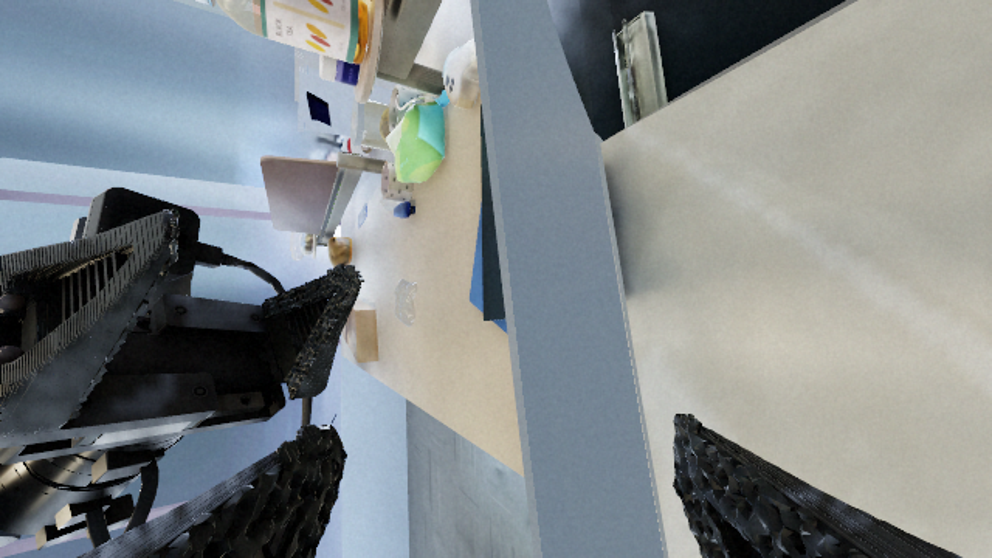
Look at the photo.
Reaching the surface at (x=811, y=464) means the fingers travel 14 cm to the right, 6 cm down and 5 cm forward.
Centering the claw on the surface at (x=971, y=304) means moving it 16 cm to the right and 2 cm up.
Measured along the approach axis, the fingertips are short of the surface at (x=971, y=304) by 4 cm.
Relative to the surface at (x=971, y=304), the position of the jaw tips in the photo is lower.
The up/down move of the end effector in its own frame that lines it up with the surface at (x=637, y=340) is 5 cm down.
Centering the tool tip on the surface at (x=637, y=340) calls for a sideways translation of 9 cm to the right.
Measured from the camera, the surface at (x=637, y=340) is 24 cm away.
